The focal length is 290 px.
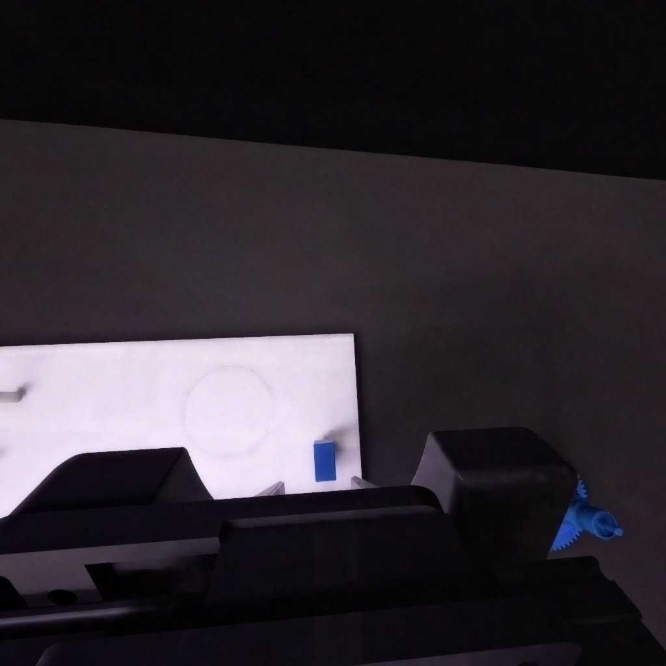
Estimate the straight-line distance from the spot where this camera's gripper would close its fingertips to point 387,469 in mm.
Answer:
73

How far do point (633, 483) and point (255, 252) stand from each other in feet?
1.073

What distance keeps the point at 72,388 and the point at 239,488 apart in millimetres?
134

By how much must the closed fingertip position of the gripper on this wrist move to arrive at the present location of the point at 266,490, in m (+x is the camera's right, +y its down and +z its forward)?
(-0.020, -0.013, -0.029)

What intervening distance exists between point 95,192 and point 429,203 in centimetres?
27.7

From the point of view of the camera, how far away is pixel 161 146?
250mm

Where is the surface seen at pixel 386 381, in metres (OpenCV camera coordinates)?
(0.039, 0.036, 0.216)

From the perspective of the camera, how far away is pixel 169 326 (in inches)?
8.60

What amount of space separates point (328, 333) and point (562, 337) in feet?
0.600

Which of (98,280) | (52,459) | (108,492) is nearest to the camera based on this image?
(108,492)

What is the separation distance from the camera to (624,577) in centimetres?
19.5

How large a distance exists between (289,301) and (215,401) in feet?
0.294

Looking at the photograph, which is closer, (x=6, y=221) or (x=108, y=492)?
(x=108, y=492)

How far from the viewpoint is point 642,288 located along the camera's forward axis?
0.785ft

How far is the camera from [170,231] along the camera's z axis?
0.768ft

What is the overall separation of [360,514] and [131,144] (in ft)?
1.089

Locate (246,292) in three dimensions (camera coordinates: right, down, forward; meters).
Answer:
(-0.067, -0.032, 0.226)

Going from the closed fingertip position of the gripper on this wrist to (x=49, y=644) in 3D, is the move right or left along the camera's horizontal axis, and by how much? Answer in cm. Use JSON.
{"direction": "left", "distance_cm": 2.3}

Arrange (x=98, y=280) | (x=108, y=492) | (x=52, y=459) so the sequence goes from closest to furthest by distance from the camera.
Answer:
(x=108, y=492) → (x=52, y=459) → (x=98, y=280)

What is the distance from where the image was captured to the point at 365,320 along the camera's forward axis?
0.738ft

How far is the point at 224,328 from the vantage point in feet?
0.721

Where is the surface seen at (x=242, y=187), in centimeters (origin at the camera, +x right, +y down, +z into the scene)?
(-7.6, -12.2, 24.5)

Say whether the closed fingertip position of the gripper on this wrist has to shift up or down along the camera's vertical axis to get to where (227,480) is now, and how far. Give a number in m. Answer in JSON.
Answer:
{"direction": "down", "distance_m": 0.019}

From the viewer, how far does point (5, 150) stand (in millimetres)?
243

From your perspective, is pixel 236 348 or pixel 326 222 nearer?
pixel 236 348

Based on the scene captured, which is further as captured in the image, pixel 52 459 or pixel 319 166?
pixel 319 166

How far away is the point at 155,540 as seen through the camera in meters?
0.034
